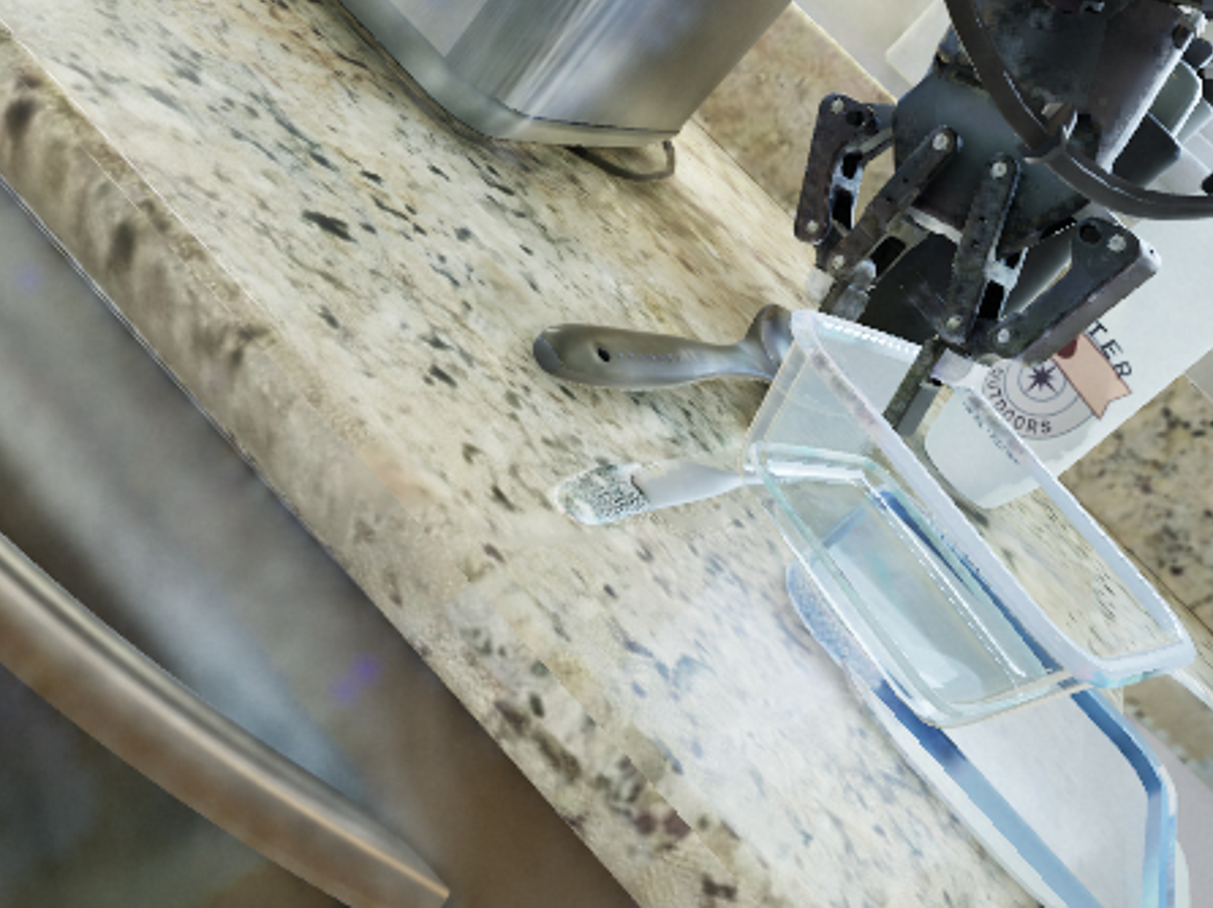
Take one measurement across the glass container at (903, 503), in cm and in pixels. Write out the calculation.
True size ≈ 13.4 cm
Opposite edges: (782, 364), (1069, 692)
Apparent size = √((1069 - 782)² + (692 - 364)²) = 436 px
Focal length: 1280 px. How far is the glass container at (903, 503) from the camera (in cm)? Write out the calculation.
Depth = focal length · true size / apparent size = 1280 · 13.4 / 436 = 39.3 cm
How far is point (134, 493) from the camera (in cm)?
38.5
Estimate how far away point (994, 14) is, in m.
0.436
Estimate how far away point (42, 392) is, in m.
0.392
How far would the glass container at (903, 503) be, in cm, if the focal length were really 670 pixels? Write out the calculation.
Depth = focal length · true size / apparent size = 670 · 13.4 / 436 = 20.6 cm
